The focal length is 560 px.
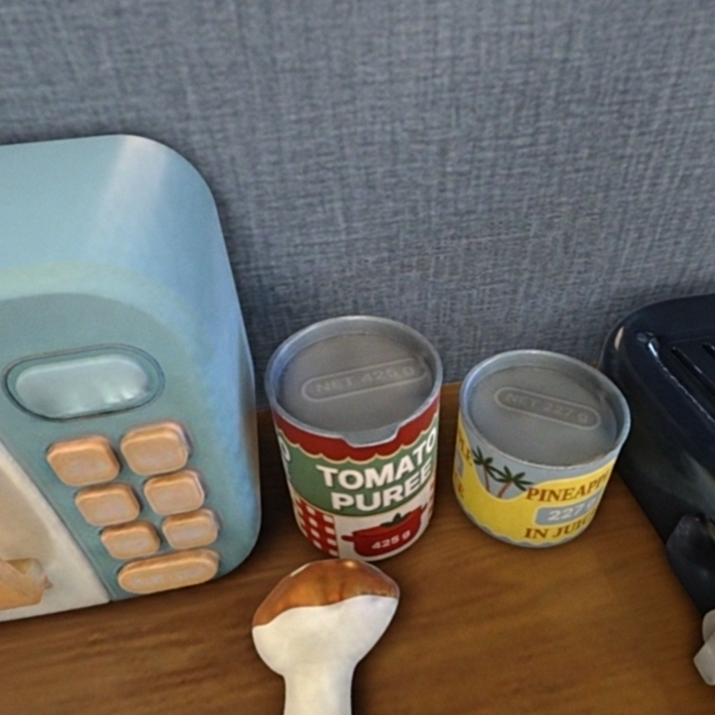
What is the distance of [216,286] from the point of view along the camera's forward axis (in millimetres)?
195

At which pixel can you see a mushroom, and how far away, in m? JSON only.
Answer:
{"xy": [324, 595], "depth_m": 0.181}

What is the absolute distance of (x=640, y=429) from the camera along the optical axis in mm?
242

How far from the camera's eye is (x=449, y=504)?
10.20 inches

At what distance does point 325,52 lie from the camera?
0.21m

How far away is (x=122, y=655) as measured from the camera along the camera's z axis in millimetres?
217

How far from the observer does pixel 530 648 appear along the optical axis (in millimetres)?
210

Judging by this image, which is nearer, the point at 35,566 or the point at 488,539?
the point at 35,566

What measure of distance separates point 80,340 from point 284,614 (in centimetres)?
10.5

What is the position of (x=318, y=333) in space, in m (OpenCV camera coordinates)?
(-0.016, -0.010, 0.233)

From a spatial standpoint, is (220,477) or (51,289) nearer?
(51,289)

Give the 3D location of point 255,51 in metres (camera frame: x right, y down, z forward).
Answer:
(-0.037, -0.111, 0.206)

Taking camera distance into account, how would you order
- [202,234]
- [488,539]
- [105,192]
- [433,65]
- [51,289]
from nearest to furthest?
[51,289] → [105,192] → [202,234] → [433,65] → [488,539]

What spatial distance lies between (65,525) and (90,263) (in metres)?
0.10

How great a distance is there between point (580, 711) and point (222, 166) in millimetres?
242

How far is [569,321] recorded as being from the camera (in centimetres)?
31.3

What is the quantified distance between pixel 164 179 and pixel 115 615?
0.17m

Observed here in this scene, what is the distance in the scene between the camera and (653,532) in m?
0.24
